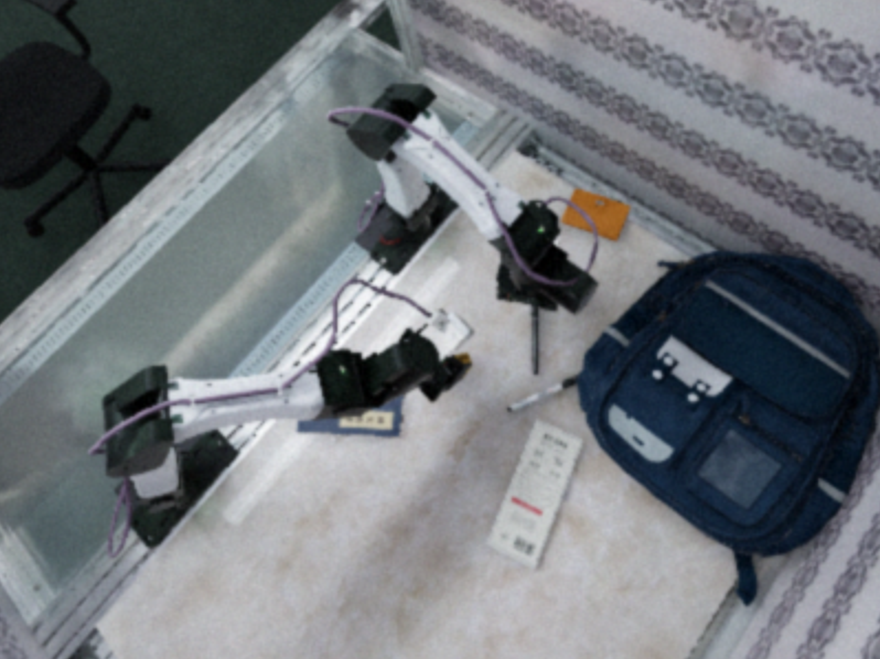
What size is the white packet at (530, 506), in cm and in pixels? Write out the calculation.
True size ≈ 20.4 cm
Opposite edges: (510, 557), (561, 430)
Size in pixels = sqrt((561 - 510)^2 + (557 - 430)^2) = 137 px
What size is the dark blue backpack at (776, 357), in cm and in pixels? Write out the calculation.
True size ≈ 44.9 cm
Opposite edges: (648, 490), (846, 286)
Size in pixels = sqrt((846 - 648)^2 + (490 - 286)^2) = 284 px
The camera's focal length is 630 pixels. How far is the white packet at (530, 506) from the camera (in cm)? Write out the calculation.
Depth = focal length * true size / size in pixels = 630 * 20.4 / 137 = 93.8 cm
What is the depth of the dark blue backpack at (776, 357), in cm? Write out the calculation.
Depth = focal length * true size / size in pixels = 630 * 44.9 / 284 = 99.6 cm
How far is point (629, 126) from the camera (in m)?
1.060
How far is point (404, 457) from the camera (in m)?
1.048
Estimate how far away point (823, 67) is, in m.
0.716
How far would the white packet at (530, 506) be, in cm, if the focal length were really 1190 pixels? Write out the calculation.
Depth = focal length * true size / size in pixels = 1190 * 20.4 / 137 = 177.2 cm
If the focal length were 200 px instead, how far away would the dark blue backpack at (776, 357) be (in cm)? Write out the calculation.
Depth = focal length * true size / size in pixels = 200 * 44.9 / 284 = 31.6 cm
